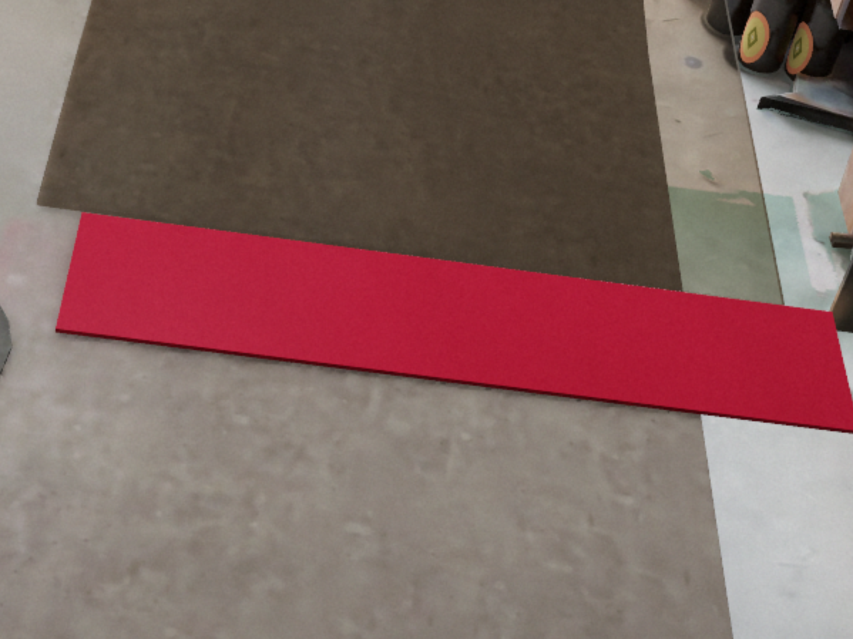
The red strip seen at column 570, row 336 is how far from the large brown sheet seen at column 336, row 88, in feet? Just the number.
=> 1.1
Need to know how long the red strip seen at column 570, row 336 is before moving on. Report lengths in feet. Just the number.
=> 1.9
